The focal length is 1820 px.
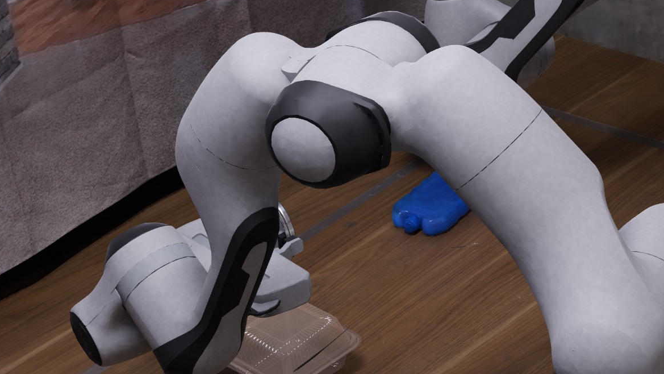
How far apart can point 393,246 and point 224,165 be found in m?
0.721

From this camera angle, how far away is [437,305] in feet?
7.633

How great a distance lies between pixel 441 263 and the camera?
7.918 ft

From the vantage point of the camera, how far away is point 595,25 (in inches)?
115.86

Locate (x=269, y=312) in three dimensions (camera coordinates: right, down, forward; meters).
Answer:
(-0.070, 0.140, 2.040)

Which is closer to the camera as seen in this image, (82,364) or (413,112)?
(413,112)

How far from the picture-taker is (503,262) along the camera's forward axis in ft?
7.873

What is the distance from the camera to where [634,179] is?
255.7cm

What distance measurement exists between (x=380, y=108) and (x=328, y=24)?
1.136 m

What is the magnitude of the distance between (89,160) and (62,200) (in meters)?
0.067

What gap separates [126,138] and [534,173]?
1.011 meters

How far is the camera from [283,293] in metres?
2.050

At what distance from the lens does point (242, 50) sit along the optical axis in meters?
1.729

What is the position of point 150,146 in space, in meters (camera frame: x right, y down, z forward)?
(-0.254, -0.057, 2.549)

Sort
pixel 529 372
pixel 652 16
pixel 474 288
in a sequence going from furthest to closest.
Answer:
pixel 652 16 > pixel 474 288 > pixel 529 372

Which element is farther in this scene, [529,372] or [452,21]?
[452,21]

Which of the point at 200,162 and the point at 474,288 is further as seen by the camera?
the point at 474,288

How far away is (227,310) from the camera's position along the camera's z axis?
1.884m

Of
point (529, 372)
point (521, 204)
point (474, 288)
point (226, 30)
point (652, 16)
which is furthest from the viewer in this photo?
point (652, 16)

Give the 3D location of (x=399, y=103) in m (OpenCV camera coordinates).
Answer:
(0.060, -0.075, 1.636)

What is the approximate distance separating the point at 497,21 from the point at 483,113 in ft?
2.712

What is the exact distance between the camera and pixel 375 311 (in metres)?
2.328

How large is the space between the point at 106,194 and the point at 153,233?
1.821 ft
